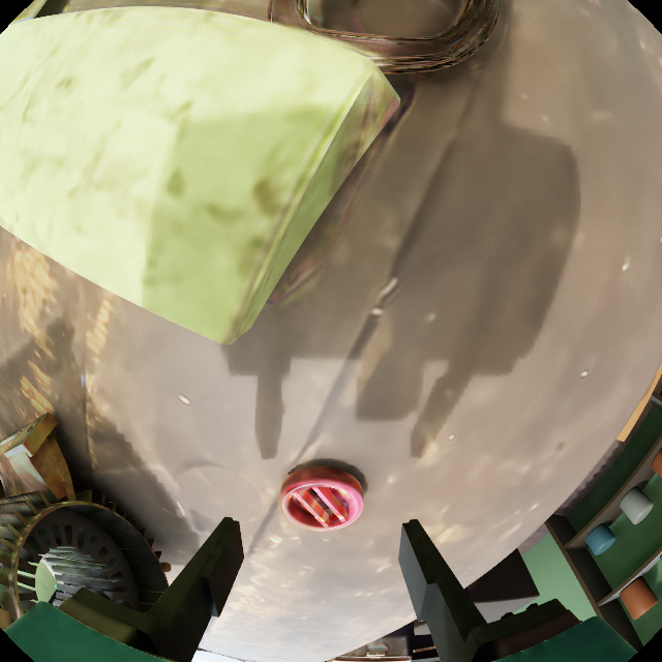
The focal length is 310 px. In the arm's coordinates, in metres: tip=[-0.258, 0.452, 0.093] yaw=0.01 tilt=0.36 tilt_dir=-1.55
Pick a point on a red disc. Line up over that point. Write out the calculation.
Red disc: pixel (335, 495)
Spot straight below the gripper: (322, 478)
Offset right in the image ≈ 0.008 m
Offset up in the image ≈ -0.015 m
Image right, in the arm's axes = (cos(yaw), sin(yaw)) = (cos(0.01), sin(0.01)) = (1.000, 0.010)
Image up, in the arm's axes = (-sin(yaw), cos(yaw)) = (-0.010, 1.000)
Move = offset right × image right + offset up × image up = 0.008 × (1.000, 0.010) + (-0.015) × (-0.010, 1.000) = (0.008, -0.015) m
Goal = tip + move = (-0.258, 0.452) + (0.008, -0.015) = (-0.250, 0.437) m
Length of the move = √(0.008² + (-0.015)²) = 0.017 m
Lined up to begin with (within 0.02 m)? 0.017 < 0.02, so yes
